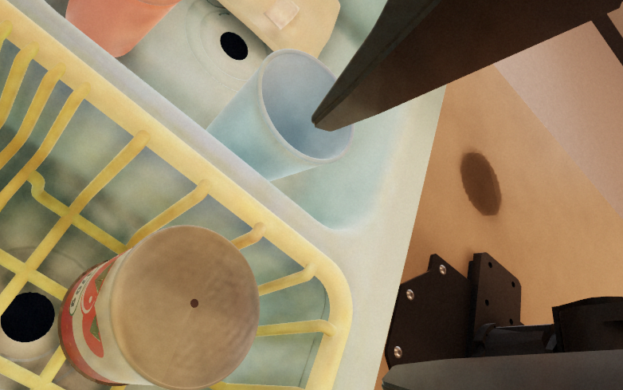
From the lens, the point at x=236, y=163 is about 6.9 inches away.
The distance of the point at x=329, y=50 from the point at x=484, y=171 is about 11.8 inches.
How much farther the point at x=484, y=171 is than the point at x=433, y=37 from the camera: 18.2 inches.
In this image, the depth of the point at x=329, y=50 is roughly 12.7 inches.
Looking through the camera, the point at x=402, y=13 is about 3.2 inches away.
